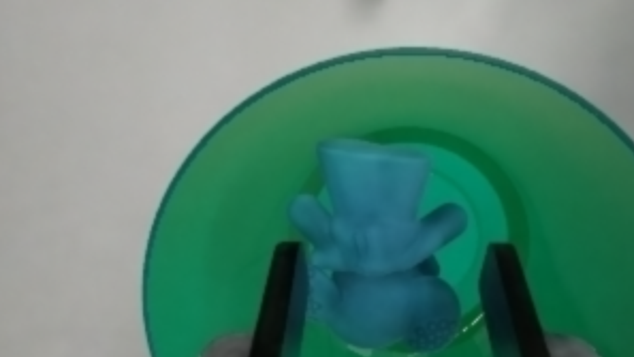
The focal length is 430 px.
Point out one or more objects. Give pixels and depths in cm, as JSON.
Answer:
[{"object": "blue toy", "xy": [400, 246], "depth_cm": 15.6}]

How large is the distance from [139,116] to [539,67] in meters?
0.175

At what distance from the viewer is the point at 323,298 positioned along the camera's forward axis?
0.545 ft

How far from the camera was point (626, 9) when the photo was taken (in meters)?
0.156

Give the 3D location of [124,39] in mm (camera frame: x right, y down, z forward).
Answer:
(-79, -59, 203)

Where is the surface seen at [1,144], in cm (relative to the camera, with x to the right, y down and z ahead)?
(-14.3, -1.5, 22.6)

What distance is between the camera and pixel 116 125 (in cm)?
21.2

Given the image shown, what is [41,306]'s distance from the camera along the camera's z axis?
24.2cm

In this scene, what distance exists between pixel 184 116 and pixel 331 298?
0.104 metres

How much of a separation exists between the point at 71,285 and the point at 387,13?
7.96 inches

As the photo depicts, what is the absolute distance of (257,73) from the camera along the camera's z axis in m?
0.193

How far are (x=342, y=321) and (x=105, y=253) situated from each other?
128 millimetres

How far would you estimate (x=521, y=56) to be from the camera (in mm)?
168

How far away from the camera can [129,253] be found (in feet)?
0.737

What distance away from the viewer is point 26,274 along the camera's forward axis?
0.239m
